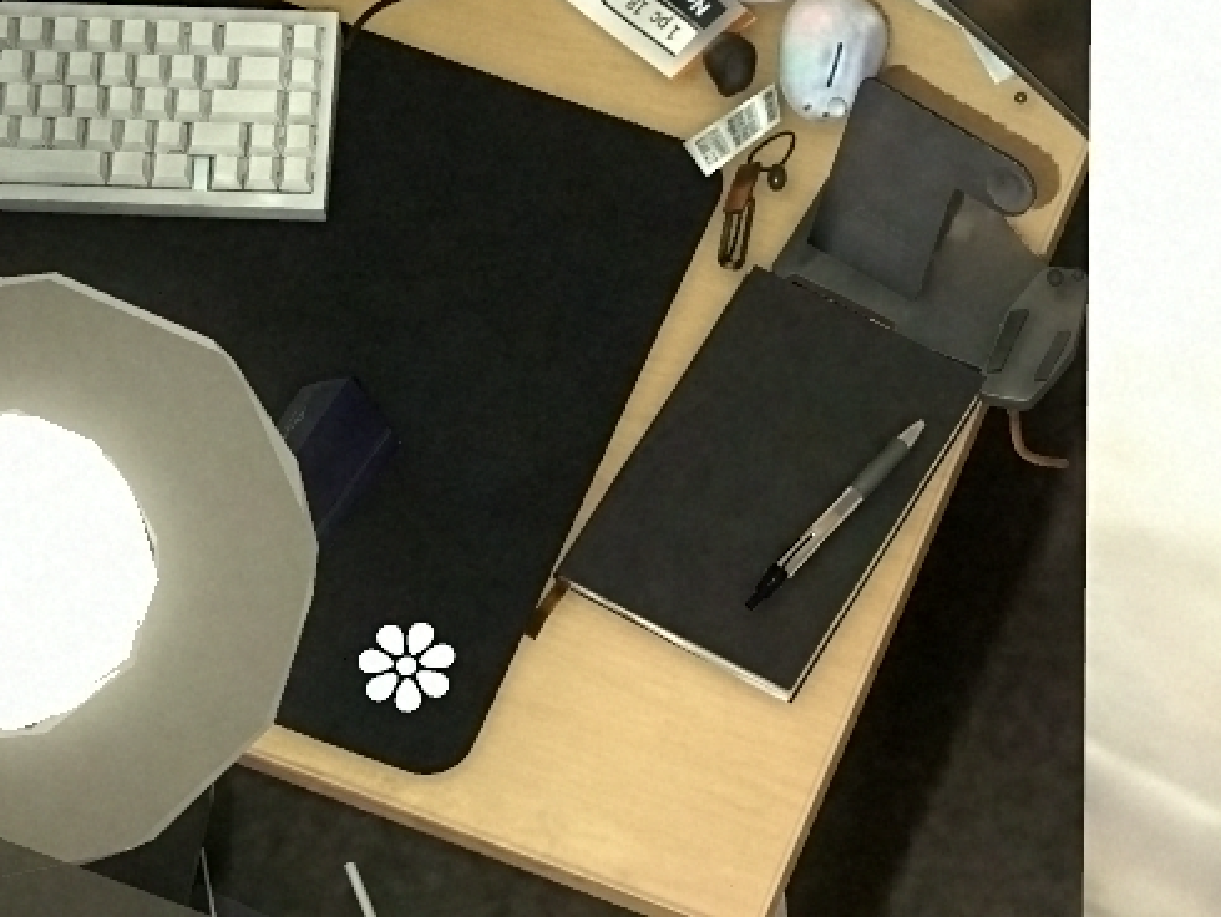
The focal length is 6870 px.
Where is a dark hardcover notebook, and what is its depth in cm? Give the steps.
Position in the image: (758, 474)
Endpoints: (670, 642), (871, 319)
Apparent span = √((871 - 670)² + (642 - 319)²) = 380 px
Real span ≈ 21.8 cm
Distance from the camera = focal length × real span / apparent span = 6870 × 21.8 / 380 = 394.1 cm
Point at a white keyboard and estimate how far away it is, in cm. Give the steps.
Position in the image: (235, 113)
Endpoints: (165, 216), (172, 7)
Apparent span = √((172 - 165)² + (216 - 7)²) = 209 px
Real span ≈ 11.9 cm
Distance from the camera = focal length × real span / apparent span = 6870 × 11.9 / 209 = 391.2 cm
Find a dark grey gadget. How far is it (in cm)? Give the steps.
Position in the image: (928, 223)
Endpoints: (830, 175), (1081, 331)
Apparent span = √((1081 - 830)² + (331 - 175)²) = 296 px
Real span ≈ 16.2 cm
Distance from the camera = focal length × real span / apparent span = 6870 × 16.2 / 296 = 376.0 cm
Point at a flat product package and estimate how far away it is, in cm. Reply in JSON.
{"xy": [671, 18], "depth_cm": 384.7}
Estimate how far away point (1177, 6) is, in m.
2.911
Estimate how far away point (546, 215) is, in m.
3.805
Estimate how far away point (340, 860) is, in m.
4.454
